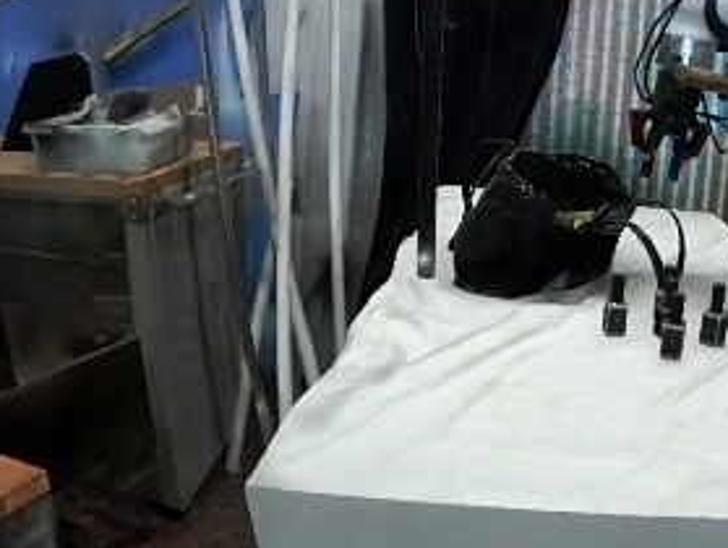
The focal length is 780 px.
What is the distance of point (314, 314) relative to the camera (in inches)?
103.83

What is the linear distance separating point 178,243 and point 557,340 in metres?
1.051

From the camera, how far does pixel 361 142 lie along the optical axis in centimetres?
239.7

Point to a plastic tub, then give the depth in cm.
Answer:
[87,134], 160.1 cm

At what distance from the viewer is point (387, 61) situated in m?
2.058

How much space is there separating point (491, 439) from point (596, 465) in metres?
0.103

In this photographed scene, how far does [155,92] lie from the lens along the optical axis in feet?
8.236

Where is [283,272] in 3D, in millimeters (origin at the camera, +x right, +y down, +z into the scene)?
(-184, -3, 1774)

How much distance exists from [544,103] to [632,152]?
281 mm

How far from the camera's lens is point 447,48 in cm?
195.6

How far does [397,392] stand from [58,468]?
100.9cm

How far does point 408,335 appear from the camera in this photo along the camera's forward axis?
3.183 ft

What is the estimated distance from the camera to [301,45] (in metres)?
2.375

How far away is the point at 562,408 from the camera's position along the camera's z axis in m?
0.768

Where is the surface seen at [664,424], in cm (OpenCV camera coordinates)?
(29.4, 15.0, 72.5)
